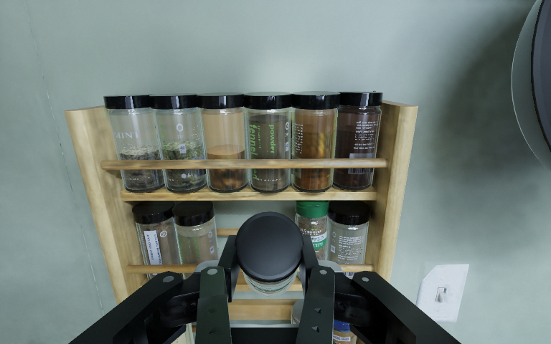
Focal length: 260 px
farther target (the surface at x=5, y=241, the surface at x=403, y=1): the surface at x=5, y=241
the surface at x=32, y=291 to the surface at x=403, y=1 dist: 680 millimetres
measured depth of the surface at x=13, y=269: 421 millimetres
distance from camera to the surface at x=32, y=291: 434 millimetres
